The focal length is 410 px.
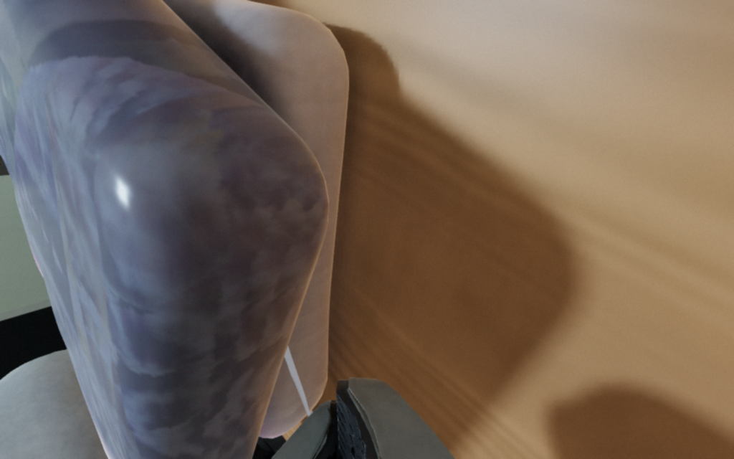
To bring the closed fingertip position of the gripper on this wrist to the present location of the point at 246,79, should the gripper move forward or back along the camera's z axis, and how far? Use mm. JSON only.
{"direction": "forward", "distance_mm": 22}

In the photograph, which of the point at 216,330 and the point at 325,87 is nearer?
the point at 216,330

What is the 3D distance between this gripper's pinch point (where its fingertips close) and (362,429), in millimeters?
42

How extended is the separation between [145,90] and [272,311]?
2.42 inches

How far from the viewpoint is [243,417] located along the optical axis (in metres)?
0.139

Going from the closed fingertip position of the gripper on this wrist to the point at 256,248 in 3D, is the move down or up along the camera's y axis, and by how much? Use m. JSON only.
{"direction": "up", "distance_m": 0.045}

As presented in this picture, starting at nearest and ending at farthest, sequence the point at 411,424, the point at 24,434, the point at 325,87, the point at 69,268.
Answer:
1. the point at 411,424
2. the point at 69,268
3. the point at 325,87
4. the point at 24,434

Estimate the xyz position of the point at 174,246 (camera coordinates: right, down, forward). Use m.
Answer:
(-0.039, 0.003, 0.083)

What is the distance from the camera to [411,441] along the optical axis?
75 millimetres

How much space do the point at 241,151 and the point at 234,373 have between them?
0.064 m

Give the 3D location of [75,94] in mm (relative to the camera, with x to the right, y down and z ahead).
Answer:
(-67, -31, 95)

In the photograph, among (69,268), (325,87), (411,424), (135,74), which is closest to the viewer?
(411,424)

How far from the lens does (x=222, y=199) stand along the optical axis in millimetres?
86

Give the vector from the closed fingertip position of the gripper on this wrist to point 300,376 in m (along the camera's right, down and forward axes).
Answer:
(-0.026, 0.024, 0.088)

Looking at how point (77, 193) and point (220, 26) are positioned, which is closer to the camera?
point (77, 193)

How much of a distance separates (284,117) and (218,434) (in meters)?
0.108

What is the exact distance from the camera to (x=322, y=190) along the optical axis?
4.22 inches

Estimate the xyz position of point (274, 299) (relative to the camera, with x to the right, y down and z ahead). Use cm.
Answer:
(-2.4, 1.8, 10.7)

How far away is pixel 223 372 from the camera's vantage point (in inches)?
4.46

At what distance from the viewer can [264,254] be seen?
0.094 meters

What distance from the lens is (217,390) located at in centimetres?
11.7

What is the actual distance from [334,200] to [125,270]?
100 millimetres

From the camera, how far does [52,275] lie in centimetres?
15.6

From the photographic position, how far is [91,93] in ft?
0.309

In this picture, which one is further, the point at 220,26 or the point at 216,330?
the point at 220,26

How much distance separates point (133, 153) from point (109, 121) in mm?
13
